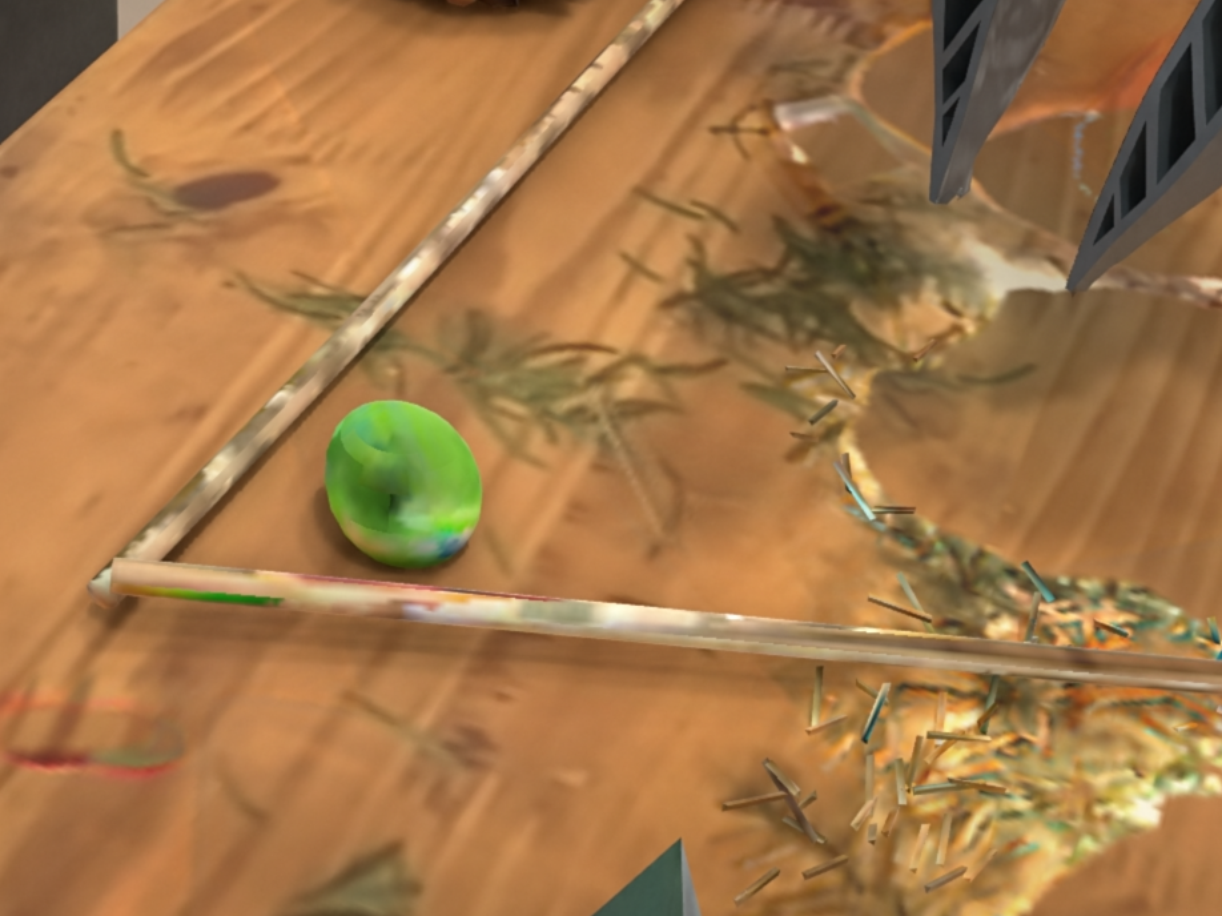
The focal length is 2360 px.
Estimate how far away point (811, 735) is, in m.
0.373
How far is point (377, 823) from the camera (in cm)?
35.2
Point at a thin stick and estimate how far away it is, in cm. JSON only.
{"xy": [175, 519], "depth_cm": 38.2}
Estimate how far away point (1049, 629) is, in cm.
40.6
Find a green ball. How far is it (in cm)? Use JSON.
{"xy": [401, 454], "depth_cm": 38.0}
